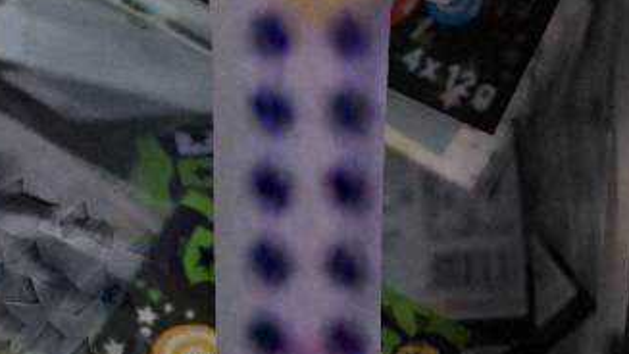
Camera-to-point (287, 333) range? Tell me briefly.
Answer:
It's roughly 103 millimetres from the lens.
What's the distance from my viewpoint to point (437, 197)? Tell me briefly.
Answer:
It's 211 millimetres away.
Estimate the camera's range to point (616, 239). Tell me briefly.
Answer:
234 millimetres.
